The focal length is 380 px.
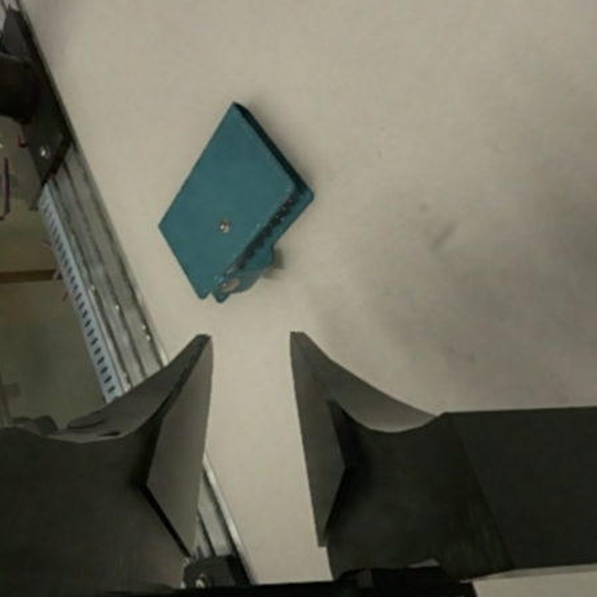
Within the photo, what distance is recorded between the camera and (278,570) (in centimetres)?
26.8

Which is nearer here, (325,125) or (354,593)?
(354,593)

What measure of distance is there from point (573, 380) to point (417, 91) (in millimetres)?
140

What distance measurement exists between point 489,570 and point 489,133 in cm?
17.1

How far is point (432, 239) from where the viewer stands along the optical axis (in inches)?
7.14

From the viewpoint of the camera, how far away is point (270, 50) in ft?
0.719

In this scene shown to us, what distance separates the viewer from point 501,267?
167 millimetres

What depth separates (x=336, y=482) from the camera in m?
0.083

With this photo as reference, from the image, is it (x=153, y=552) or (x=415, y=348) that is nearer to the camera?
(x=153, y=552)

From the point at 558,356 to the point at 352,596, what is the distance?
135 millimetres

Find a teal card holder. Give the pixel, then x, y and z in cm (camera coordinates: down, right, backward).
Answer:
[219,222], at (-4.9, -5.1, -23.7)

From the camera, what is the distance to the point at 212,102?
25.1cm

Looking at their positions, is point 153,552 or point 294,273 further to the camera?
point 294,273

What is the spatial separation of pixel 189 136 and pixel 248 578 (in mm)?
338

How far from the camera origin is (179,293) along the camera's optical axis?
0.969 feet

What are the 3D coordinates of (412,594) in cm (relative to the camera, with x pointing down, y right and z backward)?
(5.2, 2.0, -7.1)

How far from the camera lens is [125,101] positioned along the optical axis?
307 mm

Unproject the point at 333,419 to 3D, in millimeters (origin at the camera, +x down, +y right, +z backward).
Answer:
(25, 7, -81)
